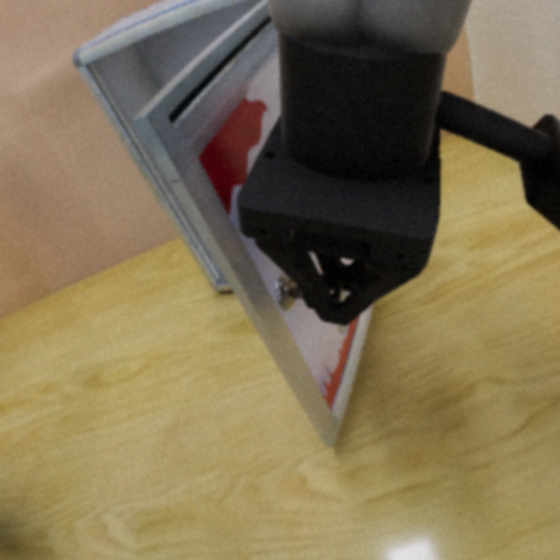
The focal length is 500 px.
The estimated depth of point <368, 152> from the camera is 6.2 inches.
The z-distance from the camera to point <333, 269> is 10.1 inches.
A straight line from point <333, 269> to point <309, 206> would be 4.0 inches long.
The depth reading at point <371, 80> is 5.4 inches.
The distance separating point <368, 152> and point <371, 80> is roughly 1.0 inches.
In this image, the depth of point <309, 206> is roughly 6.2 inches.
